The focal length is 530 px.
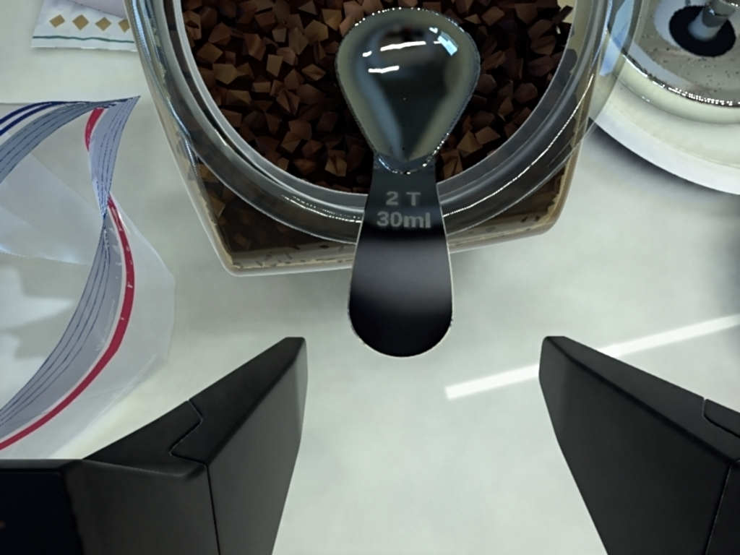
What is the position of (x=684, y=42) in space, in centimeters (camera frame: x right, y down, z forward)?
(17.2, -12.9, 29.3)

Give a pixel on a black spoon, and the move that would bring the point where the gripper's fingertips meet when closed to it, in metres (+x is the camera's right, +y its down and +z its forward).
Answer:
(386, 58), offset (-0.005, -0.095, 0.077)

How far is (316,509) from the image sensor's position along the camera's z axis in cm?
23.2

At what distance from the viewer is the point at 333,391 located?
249mm

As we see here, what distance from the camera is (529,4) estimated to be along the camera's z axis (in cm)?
19.4

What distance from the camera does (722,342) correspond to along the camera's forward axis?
0.844ft

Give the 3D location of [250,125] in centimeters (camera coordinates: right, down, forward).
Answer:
(-4.2, -5.3, 18.7)

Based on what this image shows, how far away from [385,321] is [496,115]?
0.296ft

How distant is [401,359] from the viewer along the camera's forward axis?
25.4 centimetres

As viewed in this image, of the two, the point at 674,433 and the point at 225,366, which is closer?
the point at 674,433

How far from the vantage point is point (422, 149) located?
0.174 meters

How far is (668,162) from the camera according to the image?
267mm

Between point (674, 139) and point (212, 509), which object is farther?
point (674, 139)

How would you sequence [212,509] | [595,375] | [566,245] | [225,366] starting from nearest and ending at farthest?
[212,509], [595,375], [225,366], [566,245]

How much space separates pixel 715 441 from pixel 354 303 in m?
0.088

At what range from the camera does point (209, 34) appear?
0.621 ft

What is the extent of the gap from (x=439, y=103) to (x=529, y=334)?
127mm

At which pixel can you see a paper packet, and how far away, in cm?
(65, 24), 31.4 cm

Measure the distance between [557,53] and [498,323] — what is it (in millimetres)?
124
